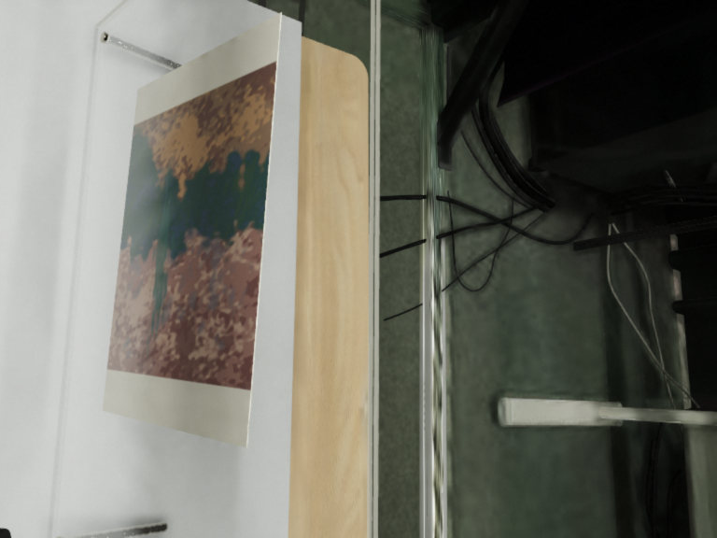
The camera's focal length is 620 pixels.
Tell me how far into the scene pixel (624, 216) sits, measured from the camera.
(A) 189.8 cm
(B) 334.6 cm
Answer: (A) 189.8 cm
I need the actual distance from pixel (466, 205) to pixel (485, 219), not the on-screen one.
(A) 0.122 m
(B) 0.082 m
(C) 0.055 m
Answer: (A) 0.122 m
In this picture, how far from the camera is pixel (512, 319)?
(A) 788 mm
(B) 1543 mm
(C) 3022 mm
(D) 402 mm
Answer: (B) 1543 mm
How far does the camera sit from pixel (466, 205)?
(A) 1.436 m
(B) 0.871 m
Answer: (A) 1.436 m
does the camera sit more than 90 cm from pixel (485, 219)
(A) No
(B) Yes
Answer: (B) Yes
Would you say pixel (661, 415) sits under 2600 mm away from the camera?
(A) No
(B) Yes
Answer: (B) Yes
